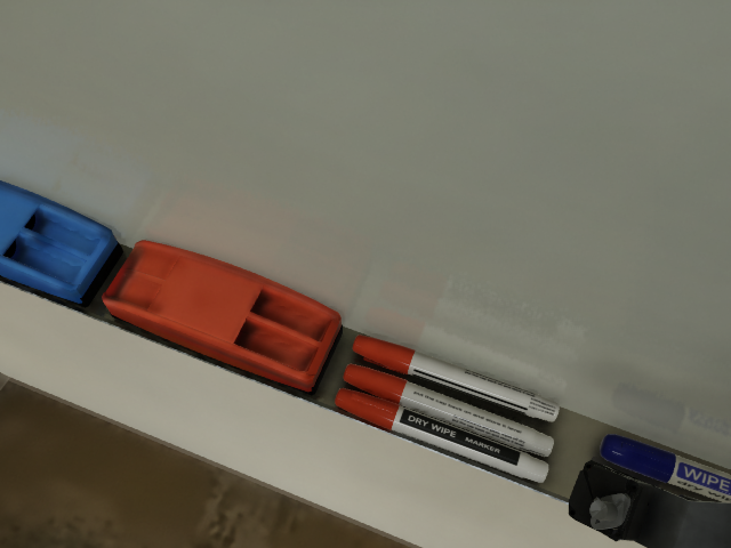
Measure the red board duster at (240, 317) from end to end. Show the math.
Physical size ≈ 15.3 cm
Opposite edges: (120, 270), (332, 354)
Apparent size = √((332 − 120)² + (354 − 270)²) = 228 px
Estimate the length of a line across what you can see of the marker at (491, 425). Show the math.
Physical size ≈ 9.7 cm
Opposite edges: (402, 392), (551, 448)
Apparent size = √((551 − 402)² + (448 − 392)²) = 159 px
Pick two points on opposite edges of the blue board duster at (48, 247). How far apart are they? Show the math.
Physical size ≈ 5.9 cm
Opposite edges: (33, 287), (65, 206)
Apparent size = √((65 − 33)² + (287 − 206)²) = 87 px
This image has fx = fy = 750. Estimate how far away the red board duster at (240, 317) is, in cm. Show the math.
Depth = focal length × physical size ÷ apparent size = 750 × 15.3 ÷ 228 = 50.3 cm
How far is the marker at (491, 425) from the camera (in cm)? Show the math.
Depth = focal length × physical size ÷ apparent size = 750 × 9.7 ÷ 159 = 45.8 cm
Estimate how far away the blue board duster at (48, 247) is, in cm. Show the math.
Depth = focal length × physical size ÷ apparent size = 750 × 5.9 ÷ 87 = 50.9 cm
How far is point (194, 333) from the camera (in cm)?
46.4
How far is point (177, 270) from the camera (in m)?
0.49
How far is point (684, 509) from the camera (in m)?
0.31
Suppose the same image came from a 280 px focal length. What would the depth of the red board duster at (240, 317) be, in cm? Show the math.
Depth = focal length × physical size ÷ apparent size = 280 × 15.3 ÷ 228 = 18.8 cm
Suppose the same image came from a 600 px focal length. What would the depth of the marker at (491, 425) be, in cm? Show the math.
Depth = focal length × physical size ÷ apparent size = 600 × 9.7 ÷ 159 = 36.6 cm
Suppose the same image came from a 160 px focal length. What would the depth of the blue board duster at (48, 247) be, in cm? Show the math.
Depth = focal length × physical size ÷ apparent size = 160 × 5.9 ÷ 87 = 10.9 cm
